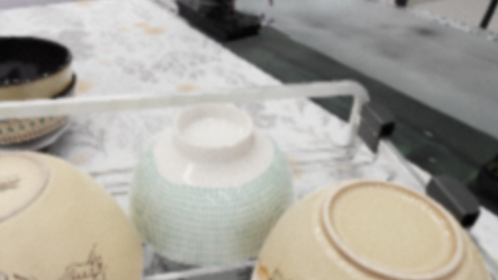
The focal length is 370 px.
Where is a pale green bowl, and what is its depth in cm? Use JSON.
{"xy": [191, 183], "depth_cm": 19.9}
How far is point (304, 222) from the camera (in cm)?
16.2
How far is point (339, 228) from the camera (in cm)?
15.4
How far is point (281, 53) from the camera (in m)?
0.580
